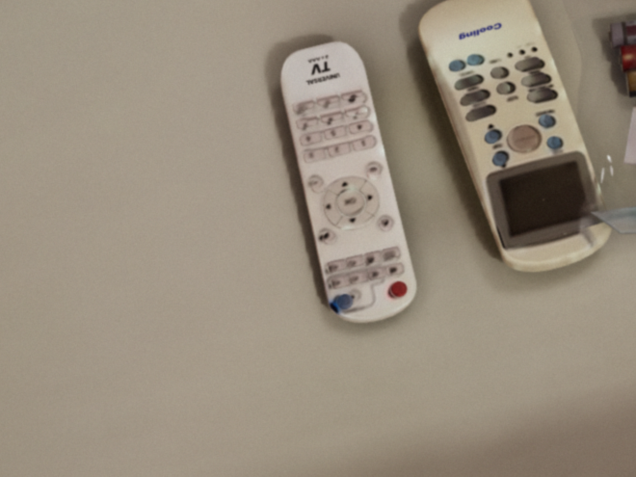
Find the true width of the white tv remote at column 322, row 137. Measure in cm. Digits only. -> 4.4
At what distance from the camera does the white tv remote at column 322, row 137 appear (cm)? Digits only. -> 88.4
Measure the white tv remote at column 322, row 137 to the cream ac remote at column 499, row 93, straight line. Measure in cm. Digits only. -> 9.3
